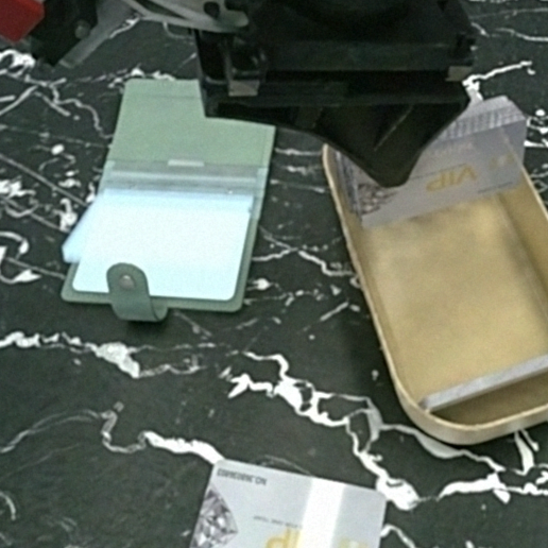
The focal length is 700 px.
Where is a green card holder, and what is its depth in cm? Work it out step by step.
Location: (174, 173)
Edges: (98, 187), (258, 219)
Apparent size = √((258 − 98)² + (219 − 187)²) = 163 px
True size ≈ 10.5 cm
Depth = focal length × true size / apparent size = 700 × 10.5 / 163 = 45.1 cm
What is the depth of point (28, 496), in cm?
34.3
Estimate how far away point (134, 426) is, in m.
0.359
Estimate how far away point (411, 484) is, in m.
0.336
